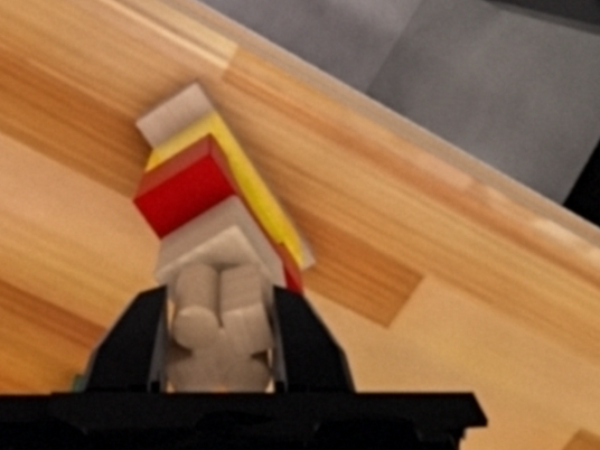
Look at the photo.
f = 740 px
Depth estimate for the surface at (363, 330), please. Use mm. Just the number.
341
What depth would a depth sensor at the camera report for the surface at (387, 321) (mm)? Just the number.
340
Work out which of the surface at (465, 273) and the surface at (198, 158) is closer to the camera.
surface at (198, 158)
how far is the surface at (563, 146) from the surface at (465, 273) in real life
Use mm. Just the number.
796
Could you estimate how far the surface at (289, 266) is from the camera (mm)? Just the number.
252
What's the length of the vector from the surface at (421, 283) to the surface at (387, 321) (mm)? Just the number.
23
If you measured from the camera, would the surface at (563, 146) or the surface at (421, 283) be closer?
surface at (421, 283)
